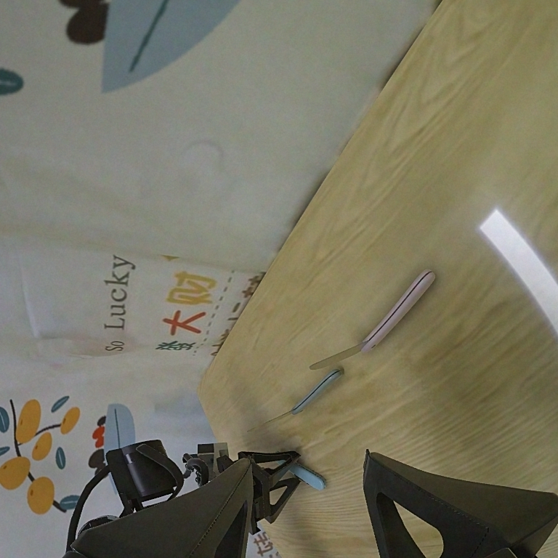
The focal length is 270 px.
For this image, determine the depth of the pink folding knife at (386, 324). Around 20.4 cm.
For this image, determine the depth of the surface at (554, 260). Around 11.7 cm.
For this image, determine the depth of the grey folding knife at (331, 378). Around 24.7 cm.
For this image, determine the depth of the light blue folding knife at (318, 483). Around 27.1 cm.
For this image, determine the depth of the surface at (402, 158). Around 20.3 cm.
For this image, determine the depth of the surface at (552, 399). Around 11.1 cm.
